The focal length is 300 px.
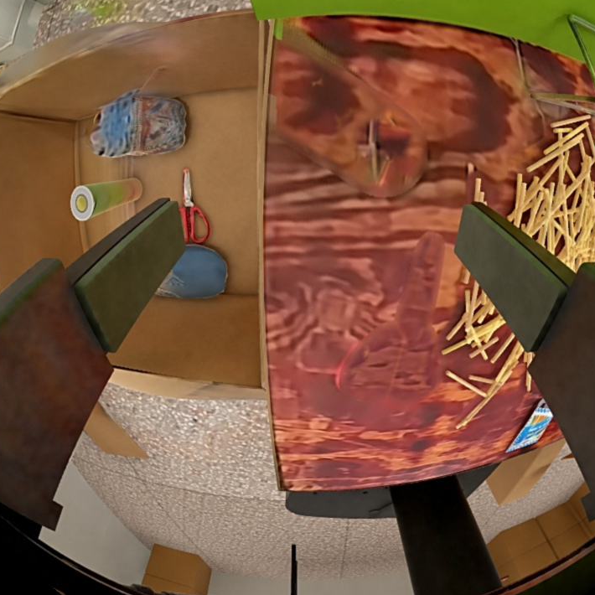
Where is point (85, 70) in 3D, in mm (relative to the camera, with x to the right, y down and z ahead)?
(-322, -302, 264)

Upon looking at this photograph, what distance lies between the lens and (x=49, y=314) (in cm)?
4.0

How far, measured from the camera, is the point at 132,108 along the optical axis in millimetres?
431

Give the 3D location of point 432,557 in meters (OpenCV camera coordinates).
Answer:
(0.219, 0.489, 0.364)

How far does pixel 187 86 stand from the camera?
0.425 meters

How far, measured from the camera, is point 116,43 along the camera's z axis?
217mm

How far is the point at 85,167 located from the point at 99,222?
0.139m

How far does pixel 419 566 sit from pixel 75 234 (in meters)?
0.986

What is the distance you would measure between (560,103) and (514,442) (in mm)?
400

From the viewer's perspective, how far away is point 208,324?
51.3cm

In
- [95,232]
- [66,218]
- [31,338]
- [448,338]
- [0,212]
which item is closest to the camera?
[31,338]

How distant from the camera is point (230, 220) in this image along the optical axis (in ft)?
1.890

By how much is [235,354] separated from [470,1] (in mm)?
477

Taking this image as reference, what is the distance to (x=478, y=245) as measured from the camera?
0.073 metres

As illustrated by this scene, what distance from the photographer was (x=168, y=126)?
1.465ft

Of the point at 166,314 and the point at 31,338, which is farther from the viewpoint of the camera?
the point at 166,314

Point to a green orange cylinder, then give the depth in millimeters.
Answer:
[131,190], 512 millimeters
